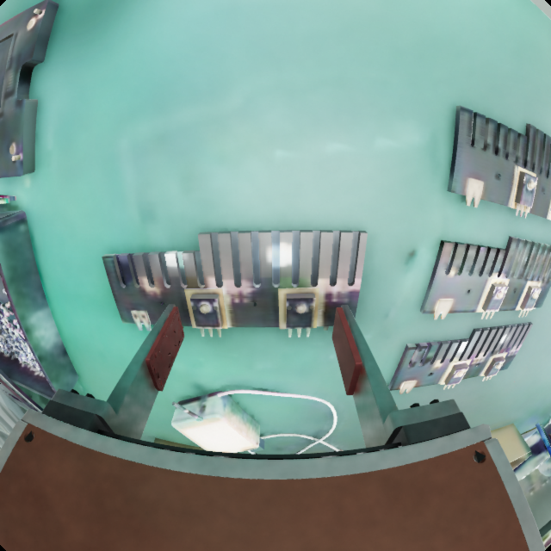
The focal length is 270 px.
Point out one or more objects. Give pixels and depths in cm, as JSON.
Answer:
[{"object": "finished heat sink", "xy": [496, 284], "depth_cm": 14.3}]

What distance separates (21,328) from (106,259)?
96mm

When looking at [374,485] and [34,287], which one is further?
[34,287]

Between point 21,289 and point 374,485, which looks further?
point 21,289

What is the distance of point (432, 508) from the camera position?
3.7 centimetres

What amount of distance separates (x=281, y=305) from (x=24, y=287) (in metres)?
0.185

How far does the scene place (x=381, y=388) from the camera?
85mm

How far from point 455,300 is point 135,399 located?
0.191 meters

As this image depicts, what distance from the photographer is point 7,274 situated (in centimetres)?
11.1

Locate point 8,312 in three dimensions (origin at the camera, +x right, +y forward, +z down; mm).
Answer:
(-248, 155, 35)

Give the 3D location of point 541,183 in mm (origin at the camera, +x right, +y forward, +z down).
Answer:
(186, 110, -64)

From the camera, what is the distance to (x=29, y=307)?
136mm

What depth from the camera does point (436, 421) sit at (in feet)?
0.204

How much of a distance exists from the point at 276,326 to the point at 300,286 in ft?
0.101

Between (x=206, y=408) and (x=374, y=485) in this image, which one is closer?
(x=374, y=485)

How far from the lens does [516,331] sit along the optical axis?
169 millimetres

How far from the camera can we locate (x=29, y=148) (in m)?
0.101

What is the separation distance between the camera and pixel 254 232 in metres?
0.135
